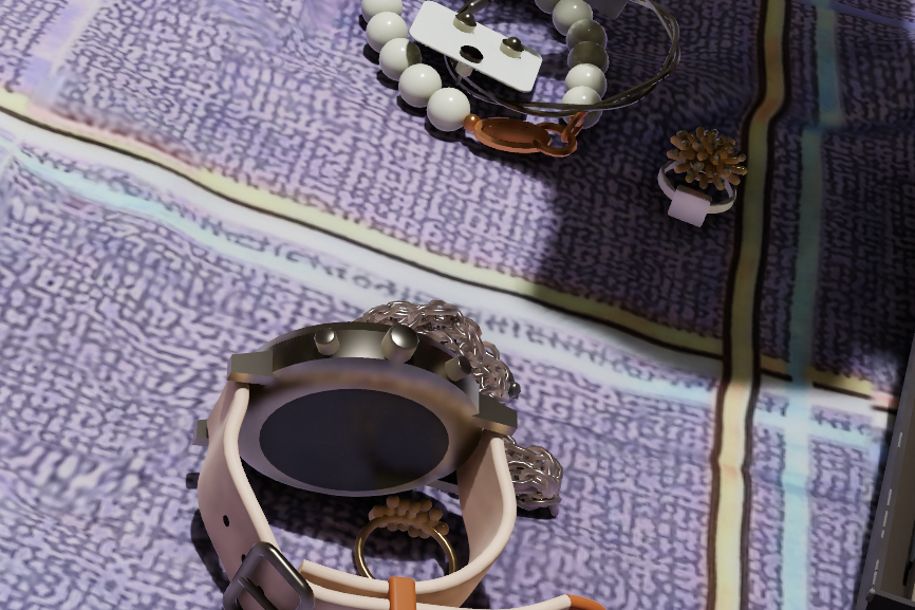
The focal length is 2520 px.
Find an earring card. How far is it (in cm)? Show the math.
Location: (512, 65)
Opposite edges: (413, 22), (533, 86)
Size in the image = sqrt((533 - 413)^2 + (86 - 22)^2) = 136 px
Actual size: about 3.0 cm
Distance = focal length * actual size / size in the image = 2520 * 3.0 / 136 = 55.6 cm
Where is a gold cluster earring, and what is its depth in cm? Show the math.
Location: (694, 151)
Opposite edges: (694, 180), (720, 136)
Size in the image = sqrt((720 - 694)^2 + (180 - 136)^2) = 51 px
Actual size: about 1.2 cm
Distance = focal length * actual size / size in the image = 2520 * 1.2 / 51 = 59.3 cm
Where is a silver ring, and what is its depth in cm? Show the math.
Location: (691, 203)
Opposite edges: (658, 181), (728, 209)
Size in the image = sqrt((728 - 658)^2 + (209 - 181)^2) = 75 px
Actual size: about 1.7 cm
Distance = focal length * actual size / size in the image = 2520 * 1.7 / 75 = 57.1 cm
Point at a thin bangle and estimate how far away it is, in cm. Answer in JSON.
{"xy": [520, 106], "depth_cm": 55.9}
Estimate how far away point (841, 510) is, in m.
0.49
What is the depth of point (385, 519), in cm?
44.5
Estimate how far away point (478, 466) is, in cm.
44.0
